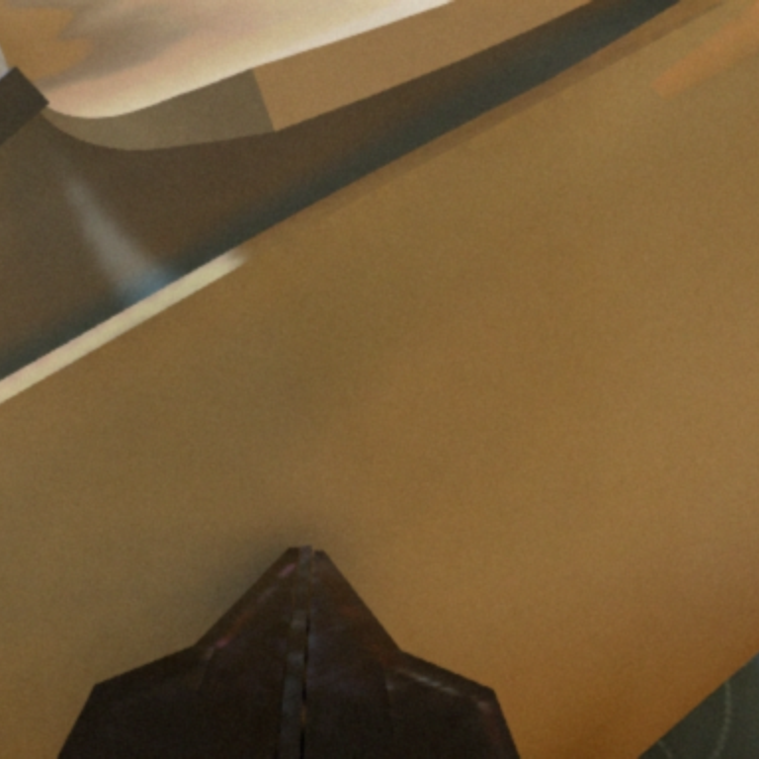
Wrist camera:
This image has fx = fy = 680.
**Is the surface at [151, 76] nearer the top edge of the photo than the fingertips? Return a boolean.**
True.

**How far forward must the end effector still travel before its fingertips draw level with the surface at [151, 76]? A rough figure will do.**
2 inches.

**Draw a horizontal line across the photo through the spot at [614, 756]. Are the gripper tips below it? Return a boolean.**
False.

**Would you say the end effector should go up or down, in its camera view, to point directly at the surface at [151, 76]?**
Up.

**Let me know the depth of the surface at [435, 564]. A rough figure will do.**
3 inches.

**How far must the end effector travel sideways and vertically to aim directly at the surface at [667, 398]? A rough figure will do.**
2 inches to the right, 1 inch up.

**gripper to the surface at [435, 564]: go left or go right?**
Right.

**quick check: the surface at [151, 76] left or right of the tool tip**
Left.

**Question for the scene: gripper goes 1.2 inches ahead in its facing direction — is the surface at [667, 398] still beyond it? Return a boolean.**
False

